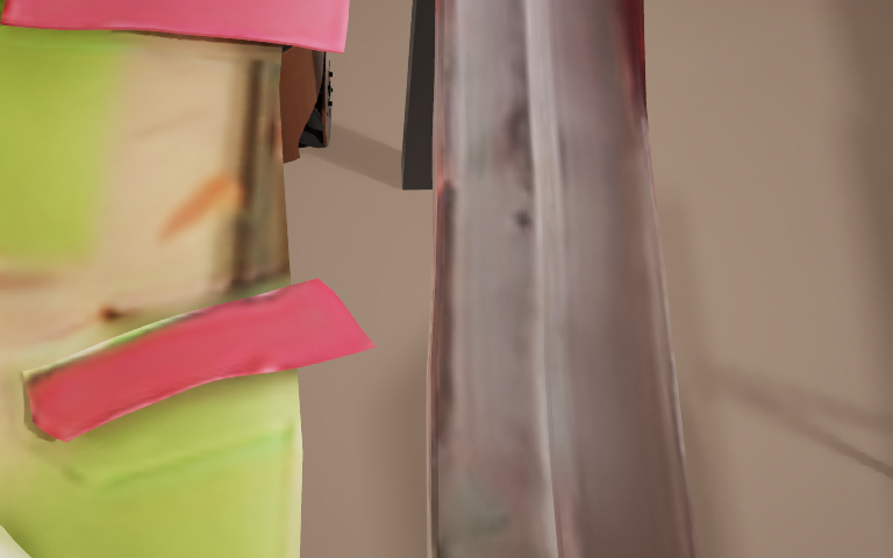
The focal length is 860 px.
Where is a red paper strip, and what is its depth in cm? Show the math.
Position in the image: (309, 330)
Endpoints: (30, 406), (348, 309)
Apparent size = sqrt((348 - 30)^2 + (406 - 309)^2) = 332 px
Physical size: about 8.6 cm
Depth = focal length * physical size / apparent size = 860 * 8.6 / 332 = 22.3 cm
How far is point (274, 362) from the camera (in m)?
0.229
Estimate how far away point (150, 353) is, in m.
0.229
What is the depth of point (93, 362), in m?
0.229
